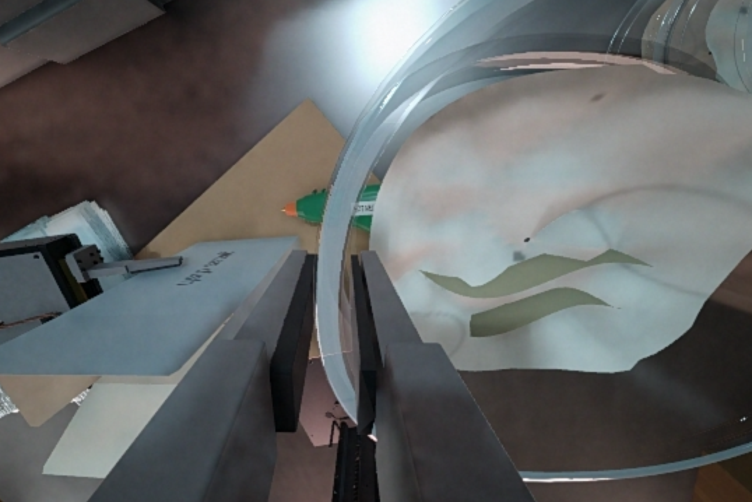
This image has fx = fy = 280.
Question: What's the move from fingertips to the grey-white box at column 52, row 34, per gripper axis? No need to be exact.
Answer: 0.27 m to the left, 0.13 m up and 0.26 m forward

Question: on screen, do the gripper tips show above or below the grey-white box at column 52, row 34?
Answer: below

